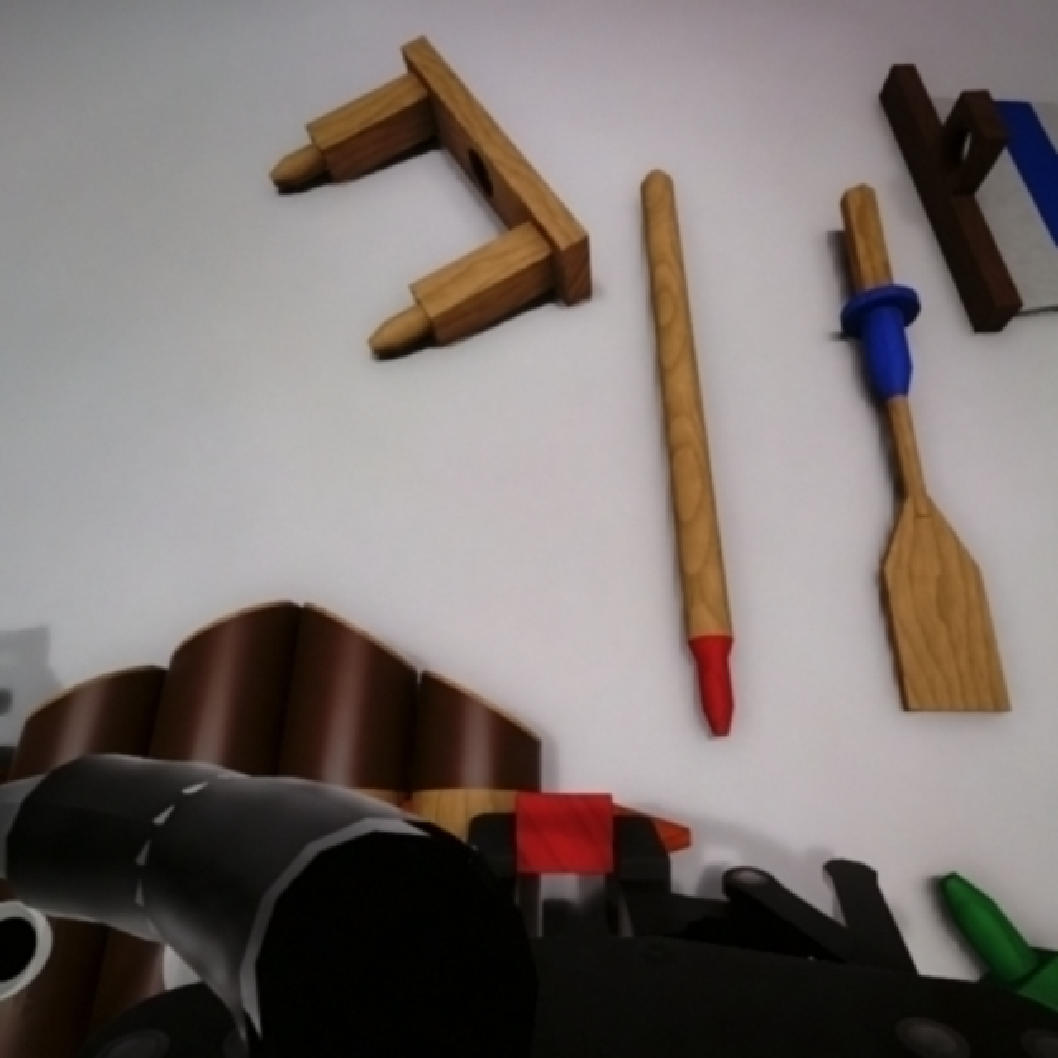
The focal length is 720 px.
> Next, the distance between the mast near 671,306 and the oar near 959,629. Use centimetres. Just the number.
12.6
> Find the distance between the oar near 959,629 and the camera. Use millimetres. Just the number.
190
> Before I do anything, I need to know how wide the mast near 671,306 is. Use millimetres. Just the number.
12
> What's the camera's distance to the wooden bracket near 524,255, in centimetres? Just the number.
22.8
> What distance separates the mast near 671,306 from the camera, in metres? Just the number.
0.230
